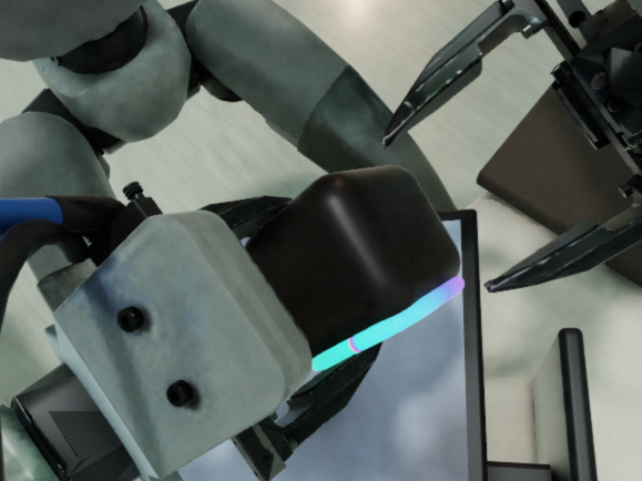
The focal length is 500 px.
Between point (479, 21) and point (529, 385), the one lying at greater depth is point (529, 385).
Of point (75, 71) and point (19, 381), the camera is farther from point (19, 381).
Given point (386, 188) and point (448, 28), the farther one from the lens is point (448, 28).
